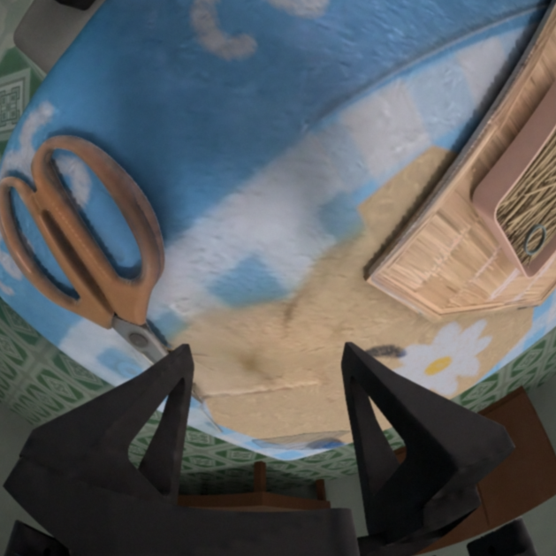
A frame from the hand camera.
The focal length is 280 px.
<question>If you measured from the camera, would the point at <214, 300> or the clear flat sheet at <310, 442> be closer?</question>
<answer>The point at <214, 300> sits closer.</answer>
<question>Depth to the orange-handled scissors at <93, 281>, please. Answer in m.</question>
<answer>About 0.14 metres.</answer>
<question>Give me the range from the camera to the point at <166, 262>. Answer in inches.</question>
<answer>Approximately 6 inches.</answer>
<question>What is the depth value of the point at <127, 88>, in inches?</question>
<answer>4 inches or so.</answer>
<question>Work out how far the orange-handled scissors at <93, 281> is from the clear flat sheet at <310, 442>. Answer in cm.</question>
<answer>roughly 29 centimetres</answer>
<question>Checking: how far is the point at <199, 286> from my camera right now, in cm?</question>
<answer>I'd estimate 16 centimetres.</answer>
